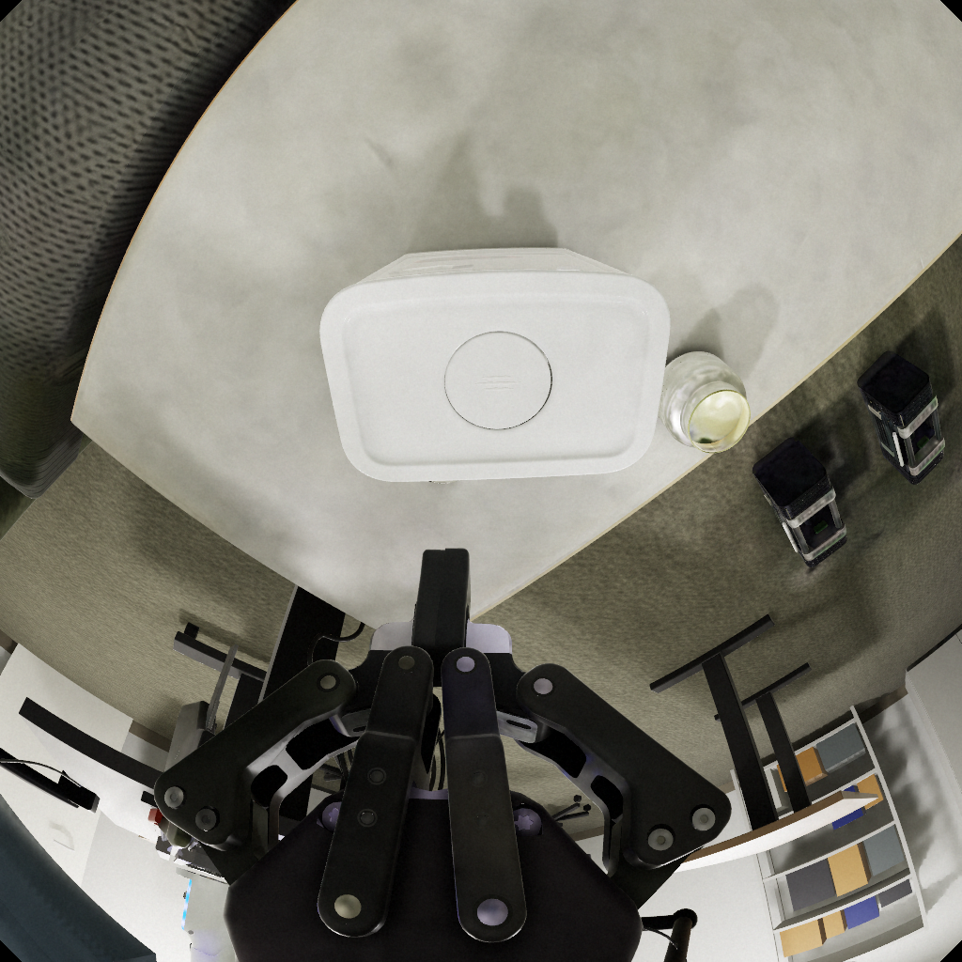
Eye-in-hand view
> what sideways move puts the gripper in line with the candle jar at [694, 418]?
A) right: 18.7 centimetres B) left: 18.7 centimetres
A
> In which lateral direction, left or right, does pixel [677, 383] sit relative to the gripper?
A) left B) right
B
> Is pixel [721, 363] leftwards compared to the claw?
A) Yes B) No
B
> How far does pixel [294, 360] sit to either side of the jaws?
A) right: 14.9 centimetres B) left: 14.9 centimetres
B
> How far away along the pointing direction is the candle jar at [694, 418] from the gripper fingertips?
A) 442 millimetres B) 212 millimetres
B
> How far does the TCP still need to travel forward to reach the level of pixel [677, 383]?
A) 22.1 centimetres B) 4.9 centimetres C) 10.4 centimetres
A
